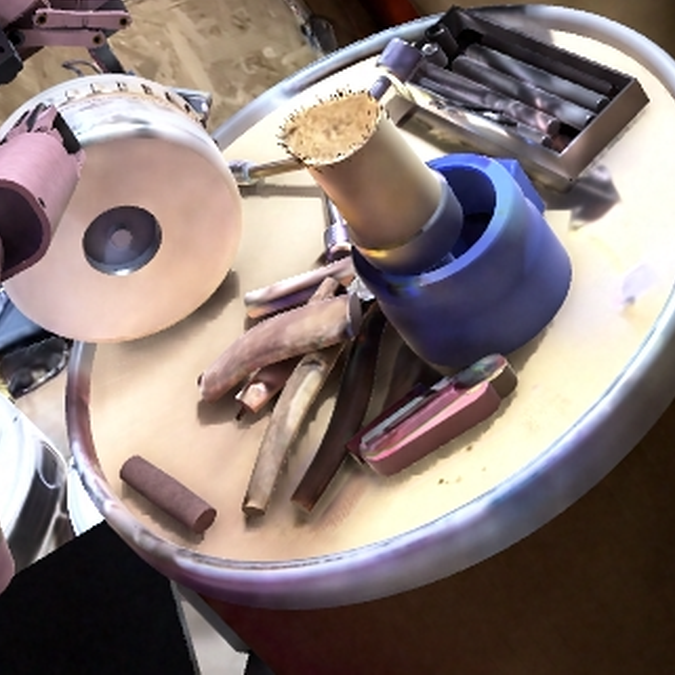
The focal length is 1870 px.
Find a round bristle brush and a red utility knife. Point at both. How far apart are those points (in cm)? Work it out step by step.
Round bristle brush: pixel (345, 154), depth ≈ 86.5 cm
Red utility knife: pixel (438, 425), depth ≈ 90.1 cm
Offset in the image plane ≈ 13.9 cm
Depth offset = 90.1 - 86.5 = 3.6 cm
Distance = sqrt(offset in the image plane^2 + depth offset^2) = sqrt(13.9^2 + 3.6^2) = 14.4 cm
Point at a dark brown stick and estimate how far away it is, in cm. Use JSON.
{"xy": [316, 476], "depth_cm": 92.9}
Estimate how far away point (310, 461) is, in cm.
95.5
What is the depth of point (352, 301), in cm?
97.4
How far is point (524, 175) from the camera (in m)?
0.966
